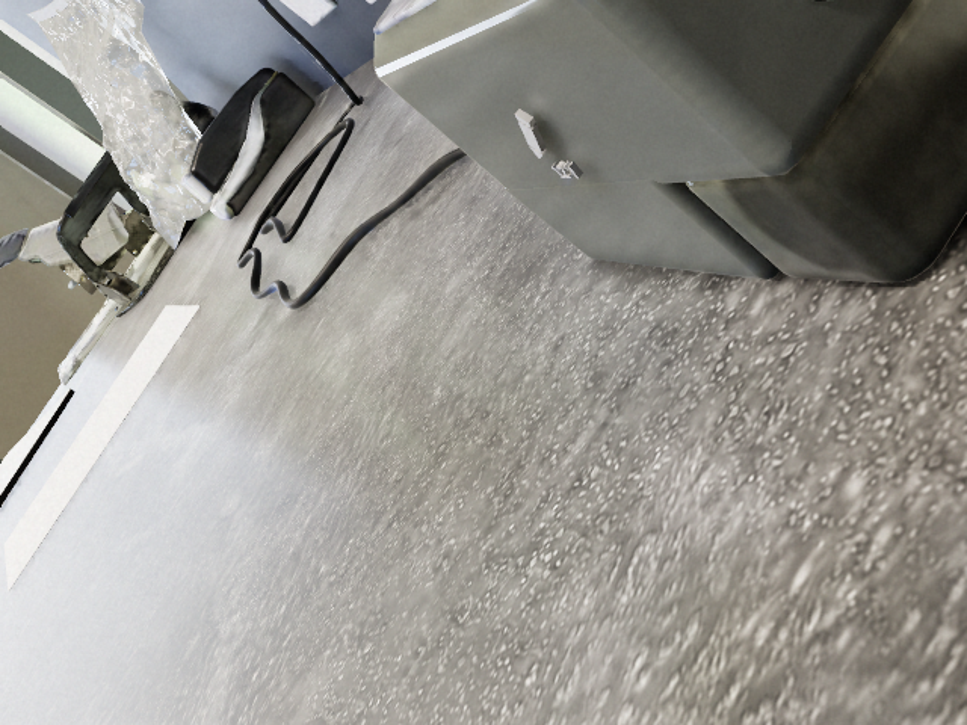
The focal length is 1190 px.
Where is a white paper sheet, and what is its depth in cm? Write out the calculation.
Position in the image: (44, 506)
Endpoints: (6, 568), (182, 306)
Apparent span = sqrt((182 - 6)^2 + (568 - 306)^2) = 316 px
Physical span ≈ 28.3 cm
Depth = focal length * physical span / apparent span = 1190 * 28.3 / 316 = 106.6 cm
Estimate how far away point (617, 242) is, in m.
0.337
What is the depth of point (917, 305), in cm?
23.3
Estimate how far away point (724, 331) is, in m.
0.288
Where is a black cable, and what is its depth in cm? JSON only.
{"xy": [274, 206], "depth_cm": 93.1}
